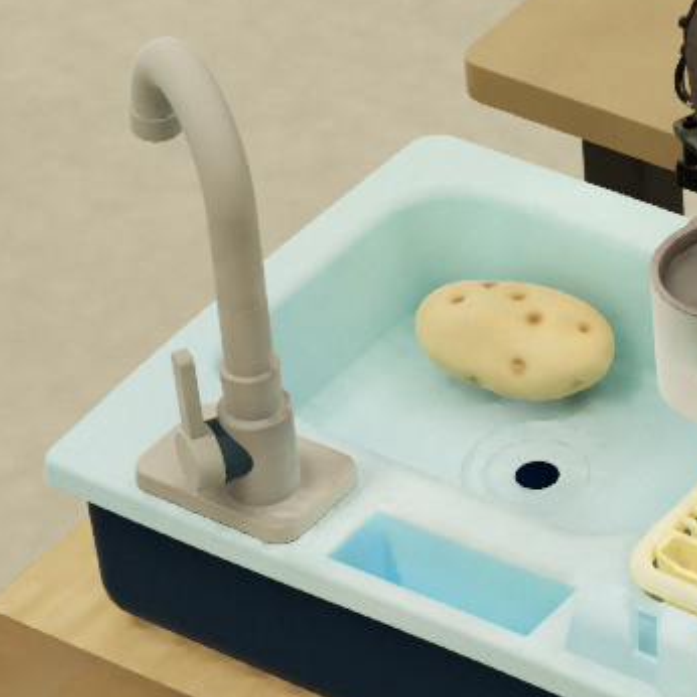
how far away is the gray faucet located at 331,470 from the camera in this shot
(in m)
Roughly 2.00 m from the viewpoint.

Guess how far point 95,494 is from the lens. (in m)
It's roughly 2.03 m from the lens.

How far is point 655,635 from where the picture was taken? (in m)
The depth is 1.92 m.

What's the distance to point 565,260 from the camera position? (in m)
2.14 m, roughly.

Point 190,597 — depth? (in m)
2.04 m from the camera.

